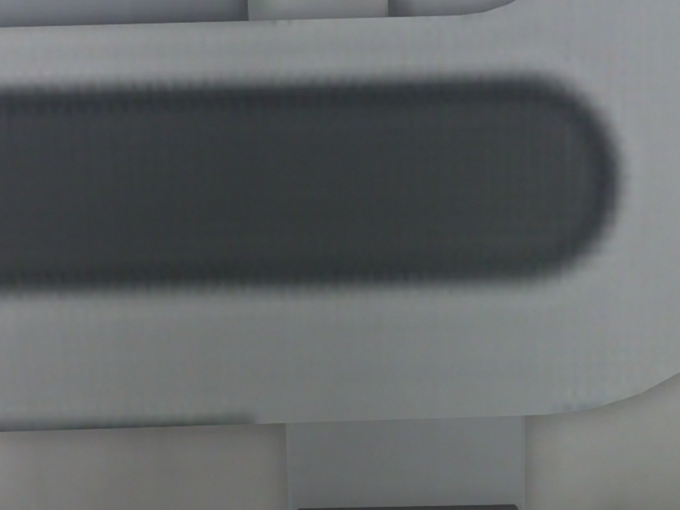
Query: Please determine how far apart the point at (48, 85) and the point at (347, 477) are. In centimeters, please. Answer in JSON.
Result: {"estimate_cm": 4.9}
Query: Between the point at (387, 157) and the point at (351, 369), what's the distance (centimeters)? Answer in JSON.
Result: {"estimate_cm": 2.2}
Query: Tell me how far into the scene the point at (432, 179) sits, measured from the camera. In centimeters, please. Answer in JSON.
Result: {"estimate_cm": 10.7}
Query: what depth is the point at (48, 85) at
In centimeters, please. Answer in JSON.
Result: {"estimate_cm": 10.8}
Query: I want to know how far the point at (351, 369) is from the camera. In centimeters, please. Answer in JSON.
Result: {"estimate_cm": 11.0}
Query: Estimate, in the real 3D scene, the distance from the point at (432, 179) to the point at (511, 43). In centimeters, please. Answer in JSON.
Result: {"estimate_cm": 1.5}
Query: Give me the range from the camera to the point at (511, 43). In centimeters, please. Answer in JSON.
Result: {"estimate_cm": 10.5}
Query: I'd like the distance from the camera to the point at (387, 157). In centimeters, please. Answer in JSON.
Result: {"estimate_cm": 10.7}
